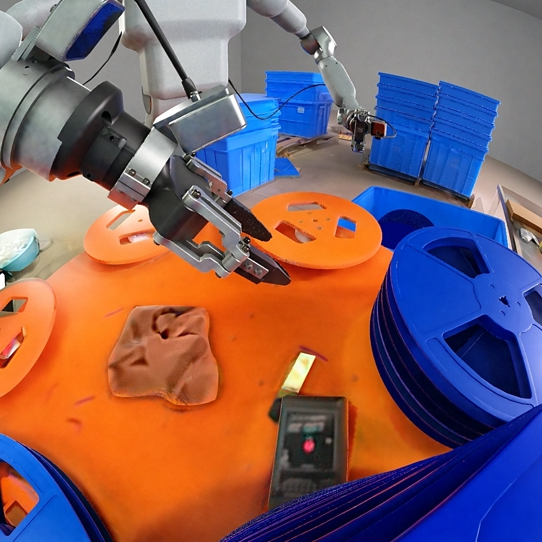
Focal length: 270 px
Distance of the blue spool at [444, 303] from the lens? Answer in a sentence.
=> The camera's distance to the blue spool at [444, 303] comes out to 246 mm.
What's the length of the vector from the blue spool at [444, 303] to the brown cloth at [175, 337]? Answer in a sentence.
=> The real-world distance between the blue spool at [444, 303] and the brown cloth at [175, 337] is approximately 339 mm.
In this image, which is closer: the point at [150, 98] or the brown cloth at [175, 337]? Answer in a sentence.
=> Between the point at [150, 98] and the brown cloth at [175, 337], the one more in the foreground is the brown cloth at [175, 337].
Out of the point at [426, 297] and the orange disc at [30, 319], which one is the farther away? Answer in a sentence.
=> Comparing the orange disc at [30, 319] and the point at [426, 297], the more distant object is the orange disc at [30, 319].
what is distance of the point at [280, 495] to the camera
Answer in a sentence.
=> Relative to the camera, the point at [280, 495] sits at a depth of 193 mm.
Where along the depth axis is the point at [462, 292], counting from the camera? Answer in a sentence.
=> The point at [462, 292] lies at roughly 256 mm from the camera.
